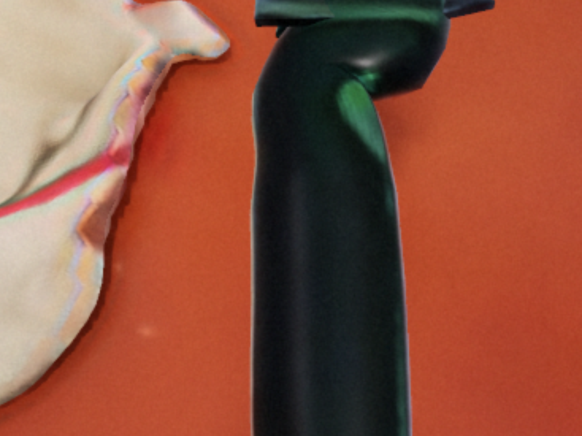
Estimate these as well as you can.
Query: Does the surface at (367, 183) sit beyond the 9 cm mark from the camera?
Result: Yes.
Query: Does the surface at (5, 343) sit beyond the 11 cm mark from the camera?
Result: Yes.
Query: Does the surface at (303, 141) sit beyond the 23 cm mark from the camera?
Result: No.
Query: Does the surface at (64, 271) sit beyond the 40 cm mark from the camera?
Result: No.
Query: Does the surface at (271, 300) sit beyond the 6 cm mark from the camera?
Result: Yes.
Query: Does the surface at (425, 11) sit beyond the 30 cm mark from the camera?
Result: No.
